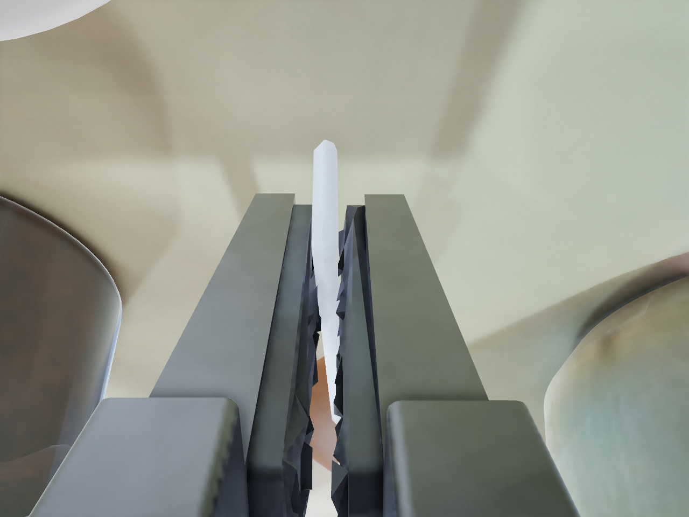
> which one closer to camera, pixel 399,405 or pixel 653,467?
Pixel 399,405 is in front.
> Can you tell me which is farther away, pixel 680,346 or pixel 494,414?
Pixel 680,346 lies farther out.
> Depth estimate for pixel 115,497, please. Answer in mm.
Estimated at 27 mm.
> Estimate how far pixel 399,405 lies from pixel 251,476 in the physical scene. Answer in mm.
10 mm or so.
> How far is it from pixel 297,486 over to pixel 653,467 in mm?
Roughly 122 mm in a straight line.
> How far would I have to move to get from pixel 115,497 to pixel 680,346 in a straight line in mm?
Just about 139 mm.
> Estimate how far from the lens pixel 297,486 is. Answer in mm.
It's 38 mm away.
